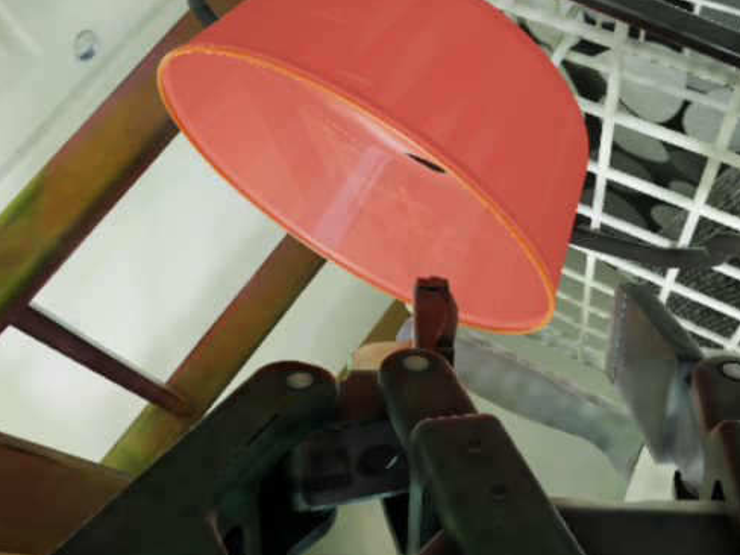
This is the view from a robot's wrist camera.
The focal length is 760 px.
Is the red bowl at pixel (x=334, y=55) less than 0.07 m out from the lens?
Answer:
no
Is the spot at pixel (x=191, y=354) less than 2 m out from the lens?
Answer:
yes
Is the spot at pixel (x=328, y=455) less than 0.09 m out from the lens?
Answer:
no
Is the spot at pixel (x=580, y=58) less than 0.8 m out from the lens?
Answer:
yes
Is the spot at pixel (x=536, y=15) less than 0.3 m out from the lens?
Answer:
yes
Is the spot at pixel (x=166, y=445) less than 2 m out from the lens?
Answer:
yes
